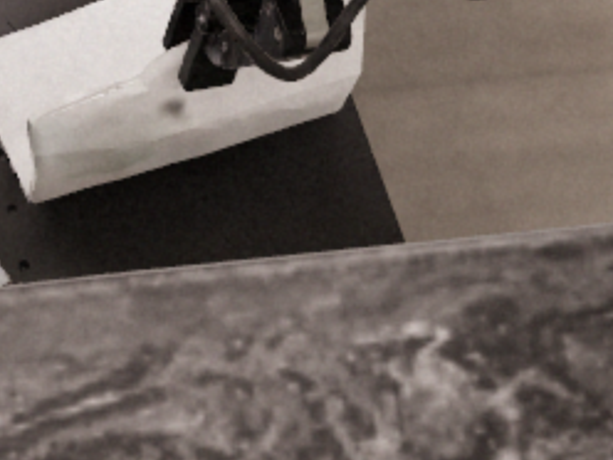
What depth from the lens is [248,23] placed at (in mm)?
796

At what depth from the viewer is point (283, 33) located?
2.425 ft

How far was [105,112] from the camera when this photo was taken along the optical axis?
85.1 cm

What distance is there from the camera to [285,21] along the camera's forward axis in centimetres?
74.0

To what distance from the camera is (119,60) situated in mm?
978
